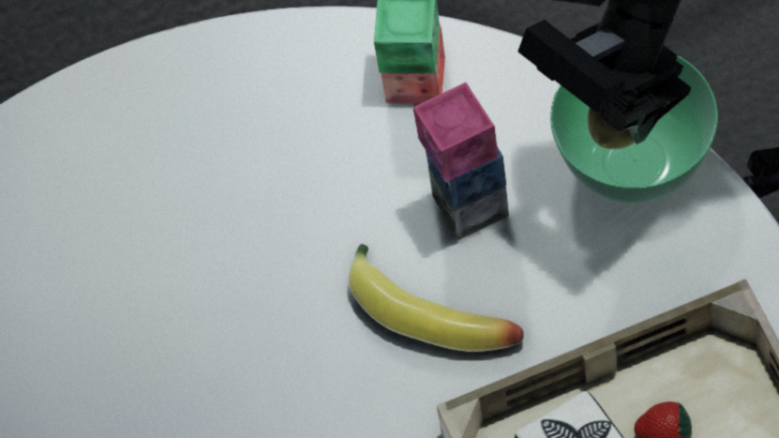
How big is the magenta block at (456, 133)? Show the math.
Physical size ≈ 7.5 cm
Edges: (437, 94), (474, 168)
Size in the image = √((474 - 437)² + (168 - 94)²) = 83 px
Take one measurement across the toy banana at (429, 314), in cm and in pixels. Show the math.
Physical size ≈ 15.4 cm
Edges: (348, 272), (496, 349)
Size in the image = √((496 - 348)² + (349 - 272)²) = 167 px
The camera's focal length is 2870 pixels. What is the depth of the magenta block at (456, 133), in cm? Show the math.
Depth = focal length × physical size / size in the image = 2870 × 7.5 / 83 = 259.3 cm
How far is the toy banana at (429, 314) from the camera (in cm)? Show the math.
Depth = focal length × physical size / size in the image = 2870 × 15.4 / 167 = 264.7 cm
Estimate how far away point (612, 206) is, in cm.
264.4
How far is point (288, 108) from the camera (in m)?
2.714
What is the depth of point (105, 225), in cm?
267.1
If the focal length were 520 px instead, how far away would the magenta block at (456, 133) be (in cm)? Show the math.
Depth = focal length × physical size / size in the image = 520 × 7.5 / 83 = 47.0 cm
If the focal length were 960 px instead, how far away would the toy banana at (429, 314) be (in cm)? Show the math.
Depth = focal length × physical size / size in the image = 960 × 15.4 / 167 = 88.5 cm
